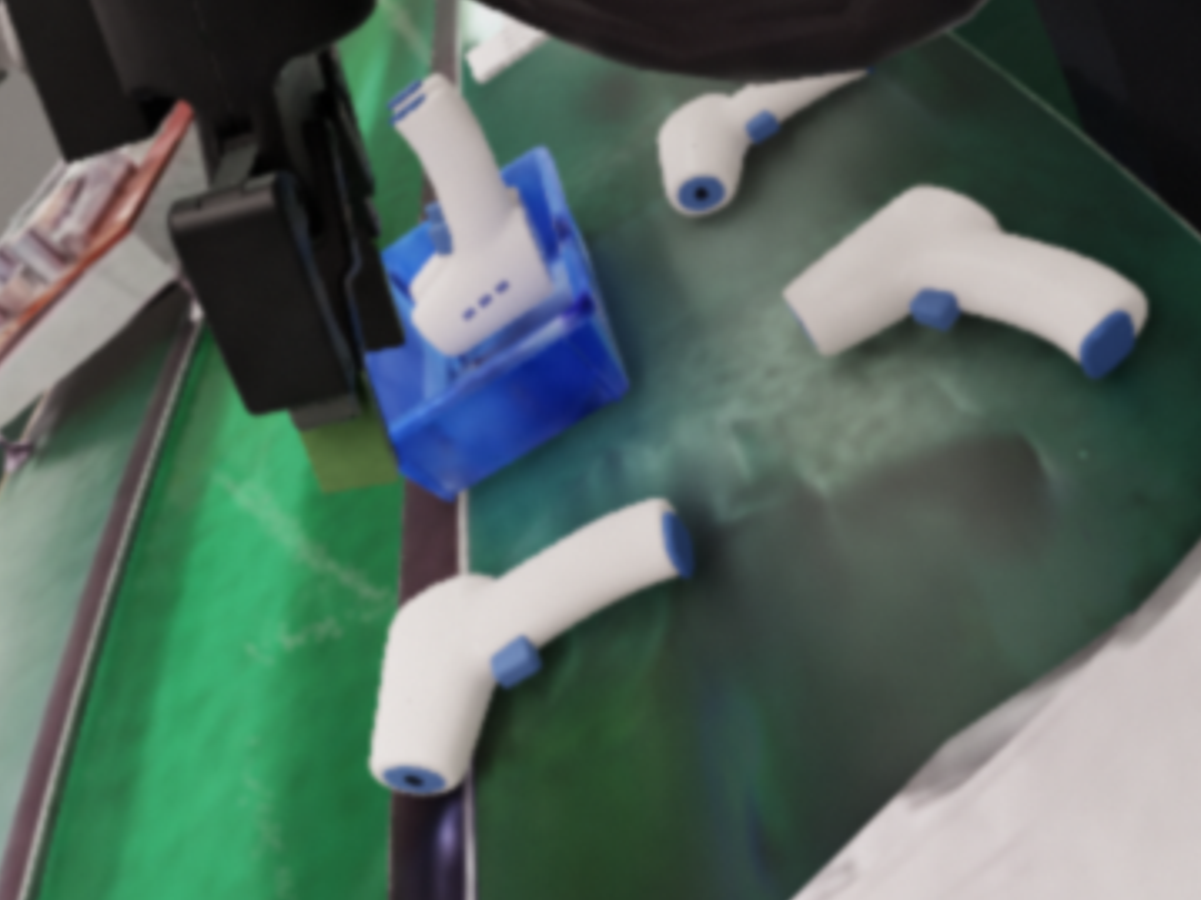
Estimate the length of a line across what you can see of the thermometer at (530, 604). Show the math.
Actual size ~ 14.6 cm
Opposite edges: (371, 748), (649, 498)
Size in the image = sqrt((649 - 371)**2 + (748 - 498)**2) = 374 px
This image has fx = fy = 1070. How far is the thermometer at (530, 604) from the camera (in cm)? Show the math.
Distance = focal length * actual size / size in the image = 1070 * 14.6 / 374 = 41.8 cm
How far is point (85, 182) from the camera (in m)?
1.178
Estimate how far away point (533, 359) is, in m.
0.492
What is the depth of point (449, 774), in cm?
38.8
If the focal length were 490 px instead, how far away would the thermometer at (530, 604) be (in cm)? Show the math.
Distance = focal length * actual size / size in the image = 490 * 14.6 / 374 = 19.1 cm
